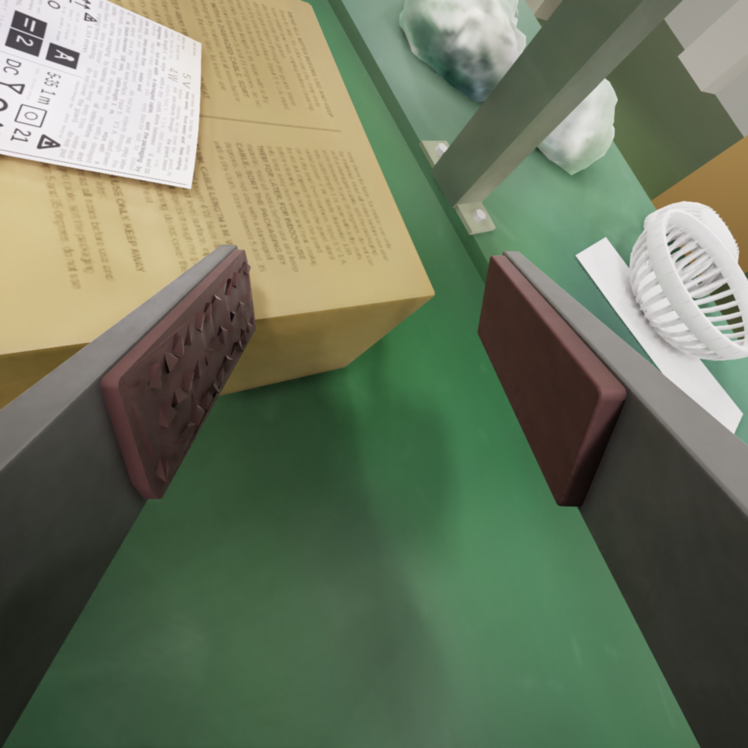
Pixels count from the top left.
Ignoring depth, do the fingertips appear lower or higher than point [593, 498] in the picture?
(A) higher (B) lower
A
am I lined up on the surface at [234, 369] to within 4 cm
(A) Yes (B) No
B
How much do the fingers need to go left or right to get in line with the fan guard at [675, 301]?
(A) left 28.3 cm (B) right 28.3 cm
B
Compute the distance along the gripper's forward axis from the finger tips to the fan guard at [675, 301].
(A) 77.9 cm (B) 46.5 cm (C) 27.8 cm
C
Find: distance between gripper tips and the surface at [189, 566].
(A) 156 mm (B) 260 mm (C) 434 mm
A
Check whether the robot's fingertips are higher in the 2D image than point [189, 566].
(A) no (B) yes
B
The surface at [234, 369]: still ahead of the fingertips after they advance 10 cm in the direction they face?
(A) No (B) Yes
A
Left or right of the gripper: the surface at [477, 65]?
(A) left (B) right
B
